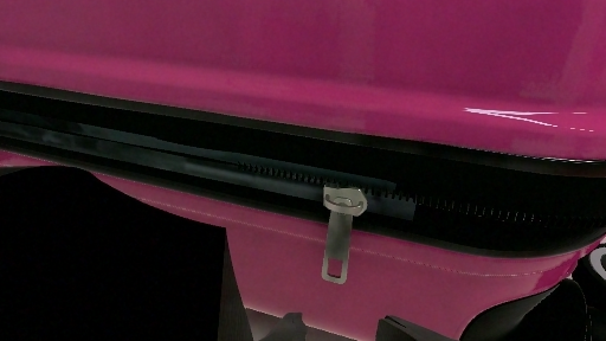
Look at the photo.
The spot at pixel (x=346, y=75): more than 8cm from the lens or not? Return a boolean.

True

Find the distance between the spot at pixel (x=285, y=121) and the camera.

~12.0cm.

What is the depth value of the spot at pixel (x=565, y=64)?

~9.2cm.

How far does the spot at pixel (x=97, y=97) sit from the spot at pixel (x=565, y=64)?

~14.8cm.

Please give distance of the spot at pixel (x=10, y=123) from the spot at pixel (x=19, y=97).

~1.8cm.

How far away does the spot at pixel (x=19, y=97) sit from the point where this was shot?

~15.5cm.

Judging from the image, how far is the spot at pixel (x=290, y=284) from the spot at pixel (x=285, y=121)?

~8.8cm.

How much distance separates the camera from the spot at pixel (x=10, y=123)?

~16.5cm.

